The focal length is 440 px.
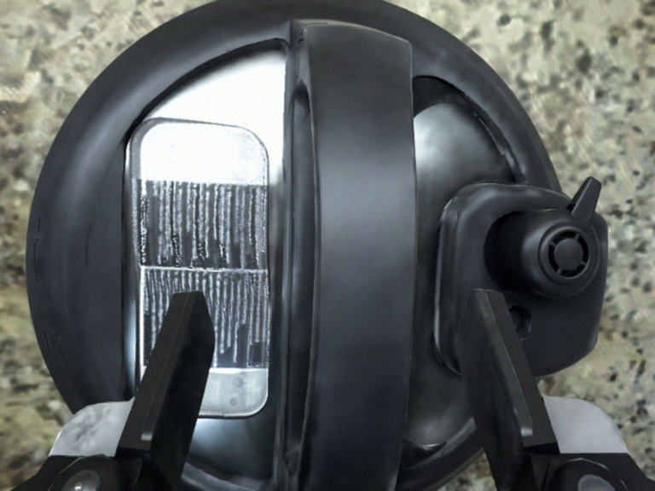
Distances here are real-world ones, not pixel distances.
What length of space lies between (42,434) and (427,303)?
0.180 m

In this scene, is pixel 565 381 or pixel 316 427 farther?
pixel 565 381

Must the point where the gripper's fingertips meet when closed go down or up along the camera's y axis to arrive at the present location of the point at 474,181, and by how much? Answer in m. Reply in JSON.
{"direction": "up", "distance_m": 0.040}

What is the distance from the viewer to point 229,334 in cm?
15.9

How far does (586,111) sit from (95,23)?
0.798 feet

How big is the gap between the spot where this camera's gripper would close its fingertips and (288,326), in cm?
4.3

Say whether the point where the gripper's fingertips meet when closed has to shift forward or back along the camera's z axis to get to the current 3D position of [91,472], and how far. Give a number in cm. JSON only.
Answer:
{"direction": "back", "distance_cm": 4.5}

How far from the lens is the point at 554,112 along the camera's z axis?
23.1 cm

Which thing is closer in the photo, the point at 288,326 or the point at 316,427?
the point at 316,427

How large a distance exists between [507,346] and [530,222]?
0.073 metres

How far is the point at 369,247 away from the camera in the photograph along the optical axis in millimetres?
111

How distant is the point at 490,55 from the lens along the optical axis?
0.222 metres

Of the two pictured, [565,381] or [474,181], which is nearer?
[474,181]

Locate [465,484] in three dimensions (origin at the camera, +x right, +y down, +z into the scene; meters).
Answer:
(0.075, 0.131, 0.239)

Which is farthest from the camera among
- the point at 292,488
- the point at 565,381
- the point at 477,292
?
the point at 565,381

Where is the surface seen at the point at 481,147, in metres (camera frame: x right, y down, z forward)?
(0.062, -0.039, 0.176)

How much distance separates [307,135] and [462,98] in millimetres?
68

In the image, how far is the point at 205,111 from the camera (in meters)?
0.154

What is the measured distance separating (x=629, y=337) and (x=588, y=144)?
11.3 cm

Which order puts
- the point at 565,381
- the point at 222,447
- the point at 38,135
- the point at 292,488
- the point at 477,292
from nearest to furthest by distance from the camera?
the point at 477,292 → the point at 292,488 → the point at 222,447 → the point at 38,135 → the point at 565,381

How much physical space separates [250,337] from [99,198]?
0.071 metres

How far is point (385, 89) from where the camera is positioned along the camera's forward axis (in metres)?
0.123

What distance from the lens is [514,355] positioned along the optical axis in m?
0.088

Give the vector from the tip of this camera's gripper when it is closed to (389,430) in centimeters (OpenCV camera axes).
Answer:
(1.5, 3.8, 0.8)

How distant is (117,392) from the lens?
0.155 meters

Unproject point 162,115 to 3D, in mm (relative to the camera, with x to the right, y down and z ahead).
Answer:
(-57, -45, 152)

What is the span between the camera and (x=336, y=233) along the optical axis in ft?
0.363
